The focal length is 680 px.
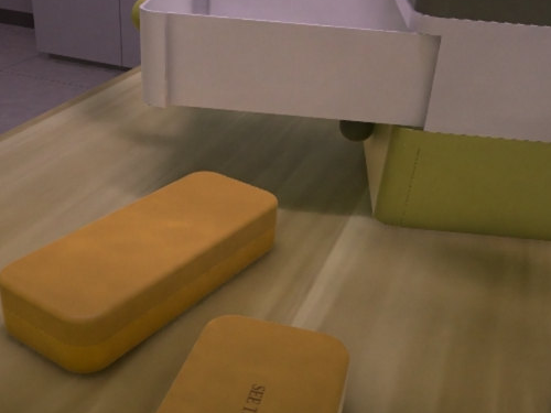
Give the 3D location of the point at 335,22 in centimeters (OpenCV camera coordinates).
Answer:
(5.2, -16.0, 59.4)

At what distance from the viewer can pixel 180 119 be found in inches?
24.11

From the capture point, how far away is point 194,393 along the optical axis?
26.2 centimetres

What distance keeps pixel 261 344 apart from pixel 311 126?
0.357m

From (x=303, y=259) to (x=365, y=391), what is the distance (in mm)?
116

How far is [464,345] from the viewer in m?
0.354

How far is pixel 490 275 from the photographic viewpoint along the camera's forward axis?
0.416 meters

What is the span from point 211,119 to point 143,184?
145 millimetres

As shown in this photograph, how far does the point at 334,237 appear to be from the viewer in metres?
0.444

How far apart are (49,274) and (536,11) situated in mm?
303

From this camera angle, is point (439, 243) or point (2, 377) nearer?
point (2, 377)

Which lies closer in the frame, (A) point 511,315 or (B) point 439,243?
(A) point 511,315

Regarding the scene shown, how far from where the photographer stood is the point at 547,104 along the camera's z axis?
41.6 cm

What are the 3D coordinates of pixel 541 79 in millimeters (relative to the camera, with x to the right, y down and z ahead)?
(160, -76, 410)

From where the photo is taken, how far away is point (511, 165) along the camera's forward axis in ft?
1.431

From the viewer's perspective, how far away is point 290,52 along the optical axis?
0.415 meters

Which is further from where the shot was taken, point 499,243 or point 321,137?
point 321,137
